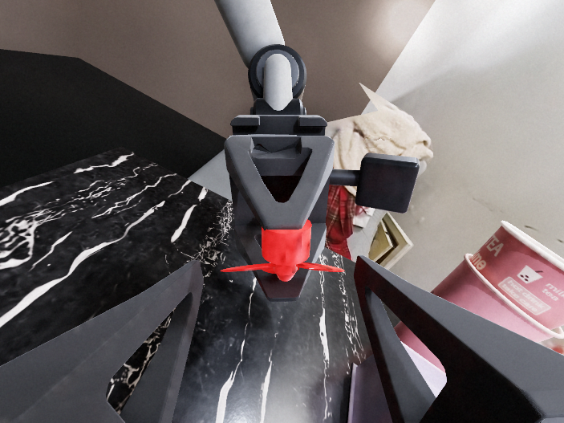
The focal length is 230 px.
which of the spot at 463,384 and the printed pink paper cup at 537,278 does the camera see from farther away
the printed pink paper cup at 537,278
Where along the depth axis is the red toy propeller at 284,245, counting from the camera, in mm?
~90mm
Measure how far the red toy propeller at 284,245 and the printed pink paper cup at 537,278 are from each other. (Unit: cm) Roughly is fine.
~21cm
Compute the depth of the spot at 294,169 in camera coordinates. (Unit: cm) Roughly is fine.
~14cm
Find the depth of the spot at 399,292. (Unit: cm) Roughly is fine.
~7cm
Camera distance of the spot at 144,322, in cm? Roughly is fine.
~7cm
